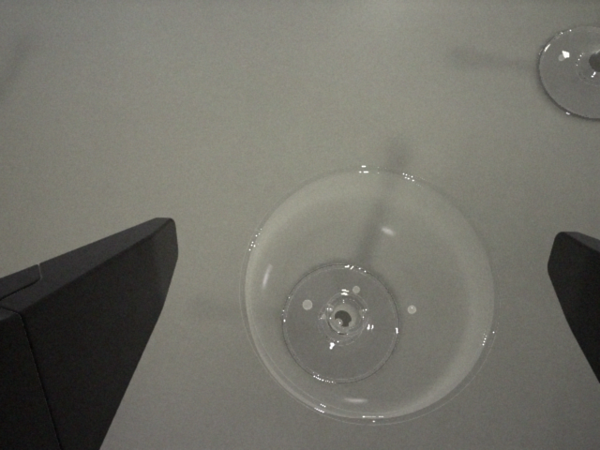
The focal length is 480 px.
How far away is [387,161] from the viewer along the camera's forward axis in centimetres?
24.8

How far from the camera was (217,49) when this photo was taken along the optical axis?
26.8 centimetres

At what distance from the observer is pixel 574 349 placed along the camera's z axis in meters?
0.22

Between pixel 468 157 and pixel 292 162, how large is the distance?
9.0cm

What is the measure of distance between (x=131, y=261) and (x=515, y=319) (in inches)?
7.63

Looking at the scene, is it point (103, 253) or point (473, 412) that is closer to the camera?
point (103, 253)

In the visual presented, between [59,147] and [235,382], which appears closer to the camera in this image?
[235,382]

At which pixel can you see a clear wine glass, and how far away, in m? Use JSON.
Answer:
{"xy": [397, 253], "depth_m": 0.153}

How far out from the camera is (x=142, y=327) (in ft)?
0.31

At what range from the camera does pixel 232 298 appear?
233 mm

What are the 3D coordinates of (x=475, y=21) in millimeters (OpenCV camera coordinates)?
(97, -113, 266)

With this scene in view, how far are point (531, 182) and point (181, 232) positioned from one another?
0.584 ft

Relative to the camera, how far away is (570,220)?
23.6 centimetres

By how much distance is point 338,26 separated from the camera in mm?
269

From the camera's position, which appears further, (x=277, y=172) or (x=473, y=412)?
(x=277, y=172)

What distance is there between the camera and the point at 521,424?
21.4 centimetres

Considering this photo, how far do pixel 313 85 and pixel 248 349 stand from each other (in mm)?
142

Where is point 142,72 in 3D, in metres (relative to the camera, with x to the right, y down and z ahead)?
(-0.087, -0.084, 0.266)
